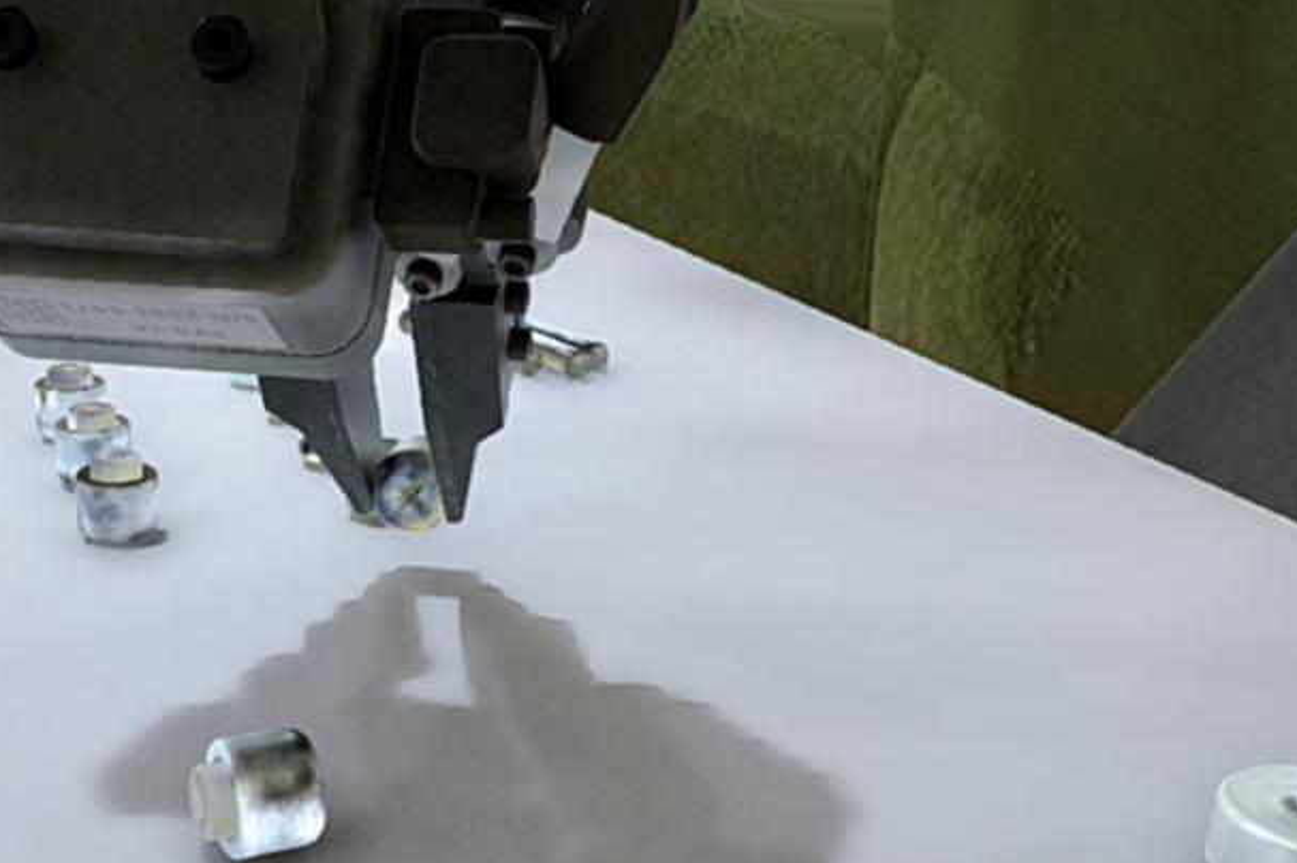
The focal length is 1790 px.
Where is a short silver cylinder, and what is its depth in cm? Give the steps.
Location: (274, 821)
Edge pixels: (260, 732), (278, 849)
Apparent size = √((278 - 260)² + (849 - 732)²) = 118 px
Actual size ≈ 1.4 cm
Depth = focal length × actual size / apparent size = 1790 × 1.4 / 118 = 21.2 cm
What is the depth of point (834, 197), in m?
1.552
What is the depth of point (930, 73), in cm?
133.8
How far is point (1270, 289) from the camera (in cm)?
69.0
